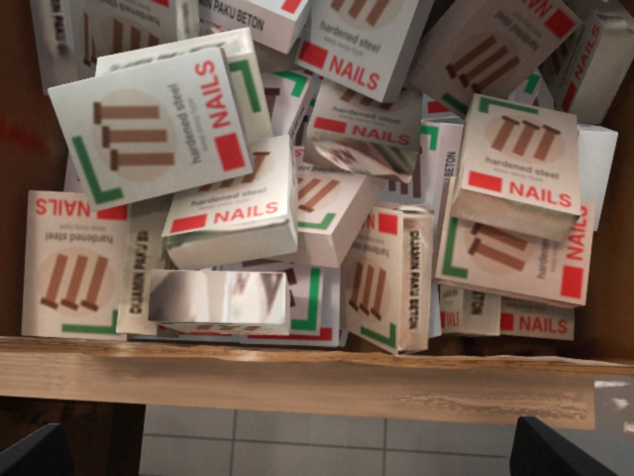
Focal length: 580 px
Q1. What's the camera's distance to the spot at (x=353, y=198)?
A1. 33.9 centimeters.

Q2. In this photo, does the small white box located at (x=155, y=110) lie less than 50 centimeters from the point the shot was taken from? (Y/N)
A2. Y.

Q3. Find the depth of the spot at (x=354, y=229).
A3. 34.5 centimeters.

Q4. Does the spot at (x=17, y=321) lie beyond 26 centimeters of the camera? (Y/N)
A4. Y.

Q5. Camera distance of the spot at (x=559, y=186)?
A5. 33.0 centimeters.

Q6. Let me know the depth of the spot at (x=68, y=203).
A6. 36.4 centimeters.

